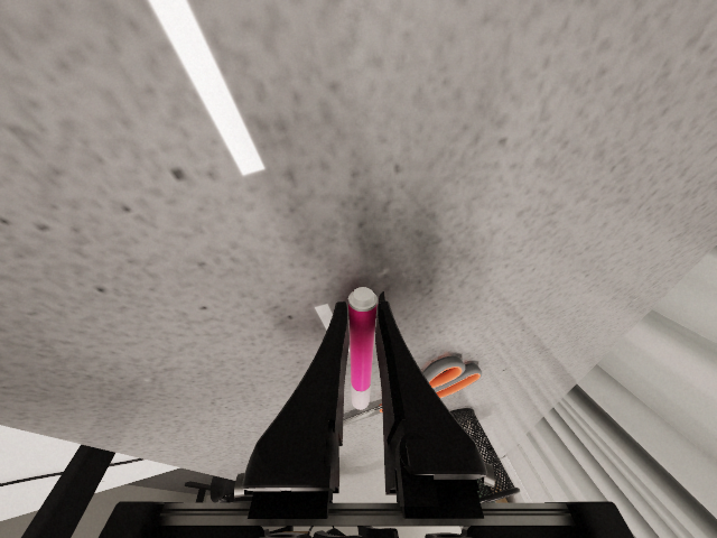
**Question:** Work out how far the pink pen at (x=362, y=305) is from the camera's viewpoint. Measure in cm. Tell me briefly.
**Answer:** Estimated at 11.4 cm.

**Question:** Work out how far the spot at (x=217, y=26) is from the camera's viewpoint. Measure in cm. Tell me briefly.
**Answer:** Estimated at 6.9 cm.

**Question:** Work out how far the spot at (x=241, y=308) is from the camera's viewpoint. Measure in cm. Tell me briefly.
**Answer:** Estimated at 14.1 cm.

